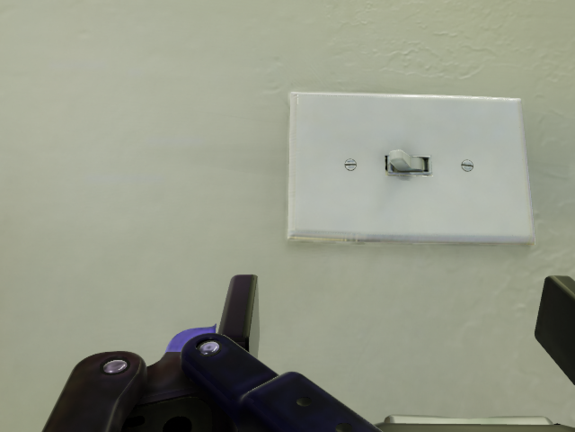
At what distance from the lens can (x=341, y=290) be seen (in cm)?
24.8

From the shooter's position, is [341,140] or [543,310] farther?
[341,140]

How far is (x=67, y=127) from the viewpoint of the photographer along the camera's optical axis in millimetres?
264

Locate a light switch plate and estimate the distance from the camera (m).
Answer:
[329,147], 0.262 m

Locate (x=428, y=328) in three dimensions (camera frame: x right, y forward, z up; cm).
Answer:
(6.8, 24.5, -5.4)

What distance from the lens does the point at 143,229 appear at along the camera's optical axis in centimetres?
25.2

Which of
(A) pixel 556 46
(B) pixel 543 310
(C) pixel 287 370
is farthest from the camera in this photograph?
(A) pixel 556 46

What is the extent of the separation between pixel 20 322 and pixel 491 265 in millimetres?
230

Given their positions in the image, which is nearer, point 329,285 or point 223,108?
point 329,285

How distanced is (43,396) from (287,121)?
17.7 cm

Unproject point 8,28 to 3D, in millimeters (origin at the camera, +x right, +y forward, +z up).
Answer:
(-152, 277, 102)

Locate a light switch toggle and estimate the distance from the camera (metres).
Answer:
(409,165), 0.259 metres

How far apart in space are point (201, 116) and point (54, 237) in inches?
3.75

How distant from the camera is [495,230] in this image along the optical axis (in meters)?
0.253

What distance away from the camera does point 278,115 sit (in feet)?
0.885

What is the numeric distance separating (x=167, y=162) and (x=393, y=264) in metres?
0.125

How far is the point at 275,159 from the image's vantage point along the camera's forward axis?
0.264 metres

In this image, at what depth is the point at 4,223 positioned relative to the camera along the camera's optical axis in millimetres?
251

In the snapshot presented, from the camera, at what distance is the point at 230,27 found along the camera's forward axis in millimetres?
282
